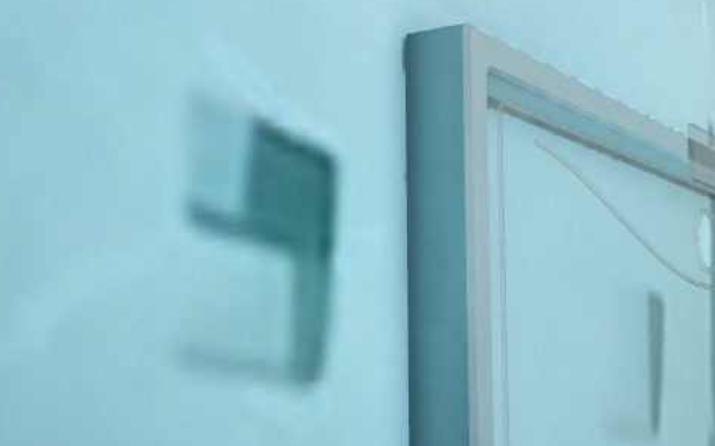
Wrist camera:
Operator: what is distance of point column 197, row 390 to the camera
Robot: 6.6 inches
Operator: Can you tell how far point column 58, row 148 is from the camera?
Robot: 6.0 inches
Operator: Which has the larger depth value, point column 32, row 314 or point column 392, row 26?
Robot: Point column 392, row 26
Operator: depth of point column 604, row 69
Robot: 11.5 inches
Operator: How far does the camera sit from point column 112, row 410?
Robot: 6.1 inches
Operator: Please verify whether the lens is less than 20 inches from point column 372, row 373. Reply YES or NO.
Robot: YES
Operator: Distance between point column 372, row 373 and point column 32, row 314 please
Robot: 2.7 inches
